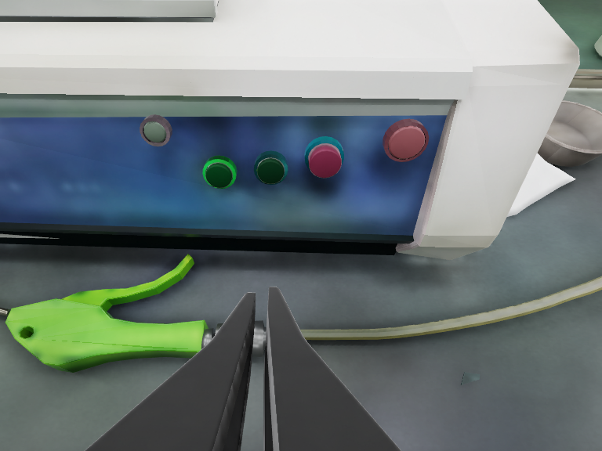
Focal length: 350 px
Quick one: fingertip distance to the pale hose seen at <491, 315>?
A) 20.0 centimeters B) 37.5 centimeters
Answer: A
For the tool to point directly at the red button seen at <328, 153>, does it move up or down in the camera picture?
A) up B) down
Answer: A
How far away along the pointing direction is the red button seen at <328, 153> from the gripper fingertips?
A) 4.4 centimeters B) 8.8 centimeters
Answer: B
how do i move the hand so it points straight at the green air gun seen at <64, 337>, left/right and up/down
A) 13.5 centimeters to the left, then 10.2 centimeters down B) 13.5 centimeters to the right, then 10.2 centimeters up C) 13.5 centimeters to the left, then 10.2 centimeters up D) 13.5 centimeters to the right, then 10.2 centimeters down
Answer: A
What's the range from the camera to the green air gun?
A) 11.5 centimeters B) 23.3 centimeters C) 16.4 centimeters
Answer: B
What's the approach distance from the fingertips to the surface at <147, 232>?
A) 5.2 centimeters B) 11.3 centimeters C) 24.3 centimeters D) 2.4 centimeters
Answer: B
